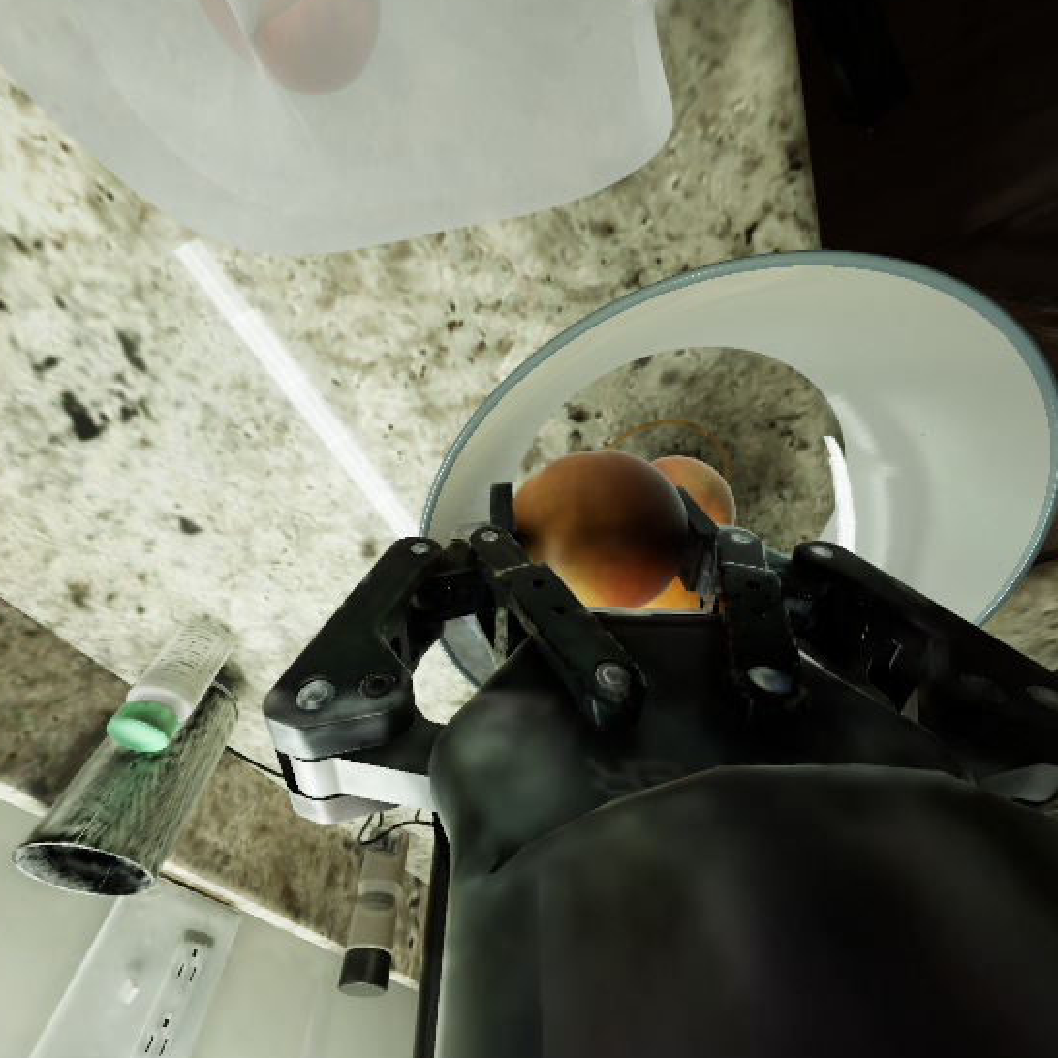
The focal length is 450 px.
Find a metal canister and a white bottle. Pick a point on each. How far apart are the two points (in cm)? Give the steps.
Metal canister: pixel (128, 836), depth: about 29.8 cm
White bottle: pixel (179, 690), depth: about 33.6 cm
Offset across the image: about 8.0 cm
Depth offset = 33.6 - 29.8 = 3.8 cm
Total distance = sqrt(offset across the image^2 + depth offset^2) = sqrt(8.0^2 + 3.8^2) = 8.9 cm
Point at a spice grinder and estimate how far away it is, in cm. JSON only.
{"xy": [374, 888], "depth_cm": 52.5}
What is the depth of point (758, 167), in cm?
21.6
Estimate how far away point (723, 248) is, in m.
0.234
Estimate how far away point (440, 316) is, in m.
0.253
